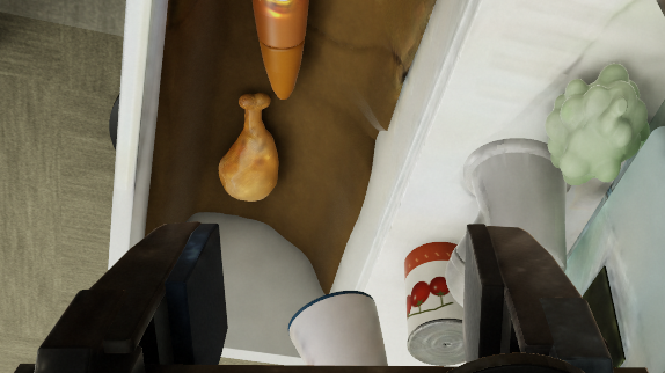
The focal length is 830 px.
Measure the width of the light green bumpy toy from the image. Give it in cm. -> 5.2 centimetres
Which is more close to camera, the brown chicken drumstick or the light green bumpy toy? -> The light green bumpy toy
